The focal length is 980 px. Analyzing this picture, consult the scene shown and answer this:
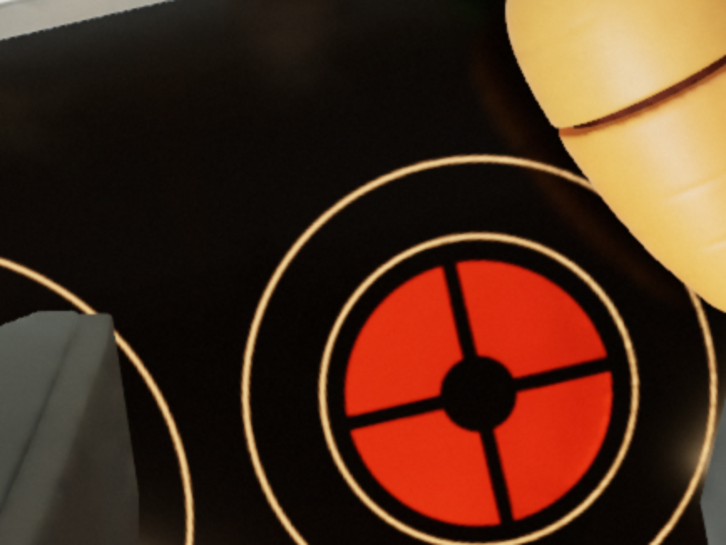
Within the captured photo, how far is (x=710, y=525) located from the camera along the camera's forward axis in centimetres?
8.8

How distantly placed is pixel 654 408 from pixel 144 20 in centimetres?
12.2

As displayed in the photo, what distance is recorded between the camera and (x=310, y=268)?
0.612 feet

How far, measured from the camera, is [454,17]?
0.604 feet

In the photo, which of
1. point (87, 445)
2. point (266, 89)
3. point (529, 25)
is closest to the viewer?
point (87, 445)

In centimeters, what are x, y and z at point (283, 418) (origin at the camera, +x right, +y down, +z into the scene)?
(-1.5, 2.8, 18.8)

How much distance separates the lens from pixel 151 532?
0.620 ft

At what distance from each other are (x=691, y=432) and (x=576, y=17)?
86 mm

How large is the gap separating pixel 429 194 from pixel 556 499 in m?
0.064

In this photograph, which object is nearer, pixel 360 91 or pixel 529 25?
pixel 529 25

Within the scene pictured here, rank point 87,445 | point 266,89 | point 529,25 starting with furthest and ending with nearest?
point 266,89 > point 529,25 > point 87,445

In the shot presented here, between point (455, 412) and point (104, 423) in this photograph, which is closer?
point (104, 423)

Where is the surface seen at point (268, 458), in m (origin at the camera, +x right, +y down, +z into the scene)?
(-0.018, 0.036, 0.188)

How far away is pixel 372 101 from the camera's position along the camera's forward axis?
0.606 ft

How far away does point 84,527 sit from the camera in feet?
0.221

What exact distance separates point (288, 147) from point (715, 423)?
98 millimetres

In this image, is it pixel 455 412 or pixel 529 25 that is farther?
pixel 455 412

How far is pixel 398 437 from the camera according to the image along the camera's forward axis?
0.189 m

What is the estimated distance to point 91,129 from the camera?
0.604 feet

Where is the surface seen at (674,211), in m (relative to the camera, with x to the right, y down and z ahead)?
(0.051, -0.010, 0.159)

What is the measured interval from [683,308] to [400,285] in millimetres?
54

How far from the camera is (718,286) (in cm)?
16.8

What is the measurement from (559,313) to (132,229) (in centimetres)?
8.3
